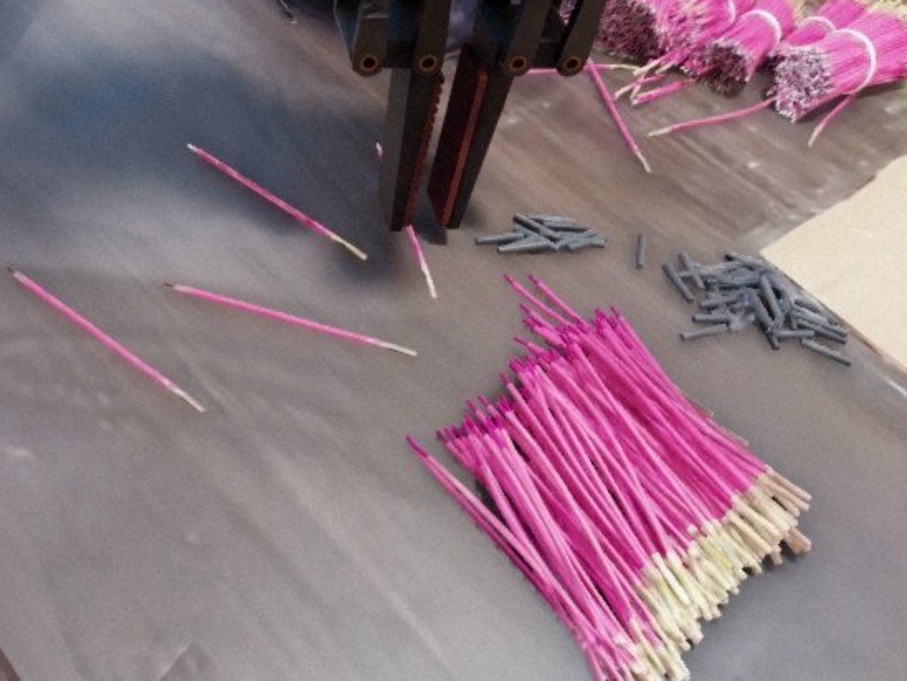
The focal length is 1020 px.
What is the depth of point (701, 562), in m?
0.293
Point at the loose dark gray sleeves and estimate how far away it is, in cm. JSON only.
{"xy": [739, 278], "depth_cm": 40.7}
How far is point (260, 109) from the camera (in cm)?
44.7
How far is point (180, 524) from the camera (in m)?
0.292
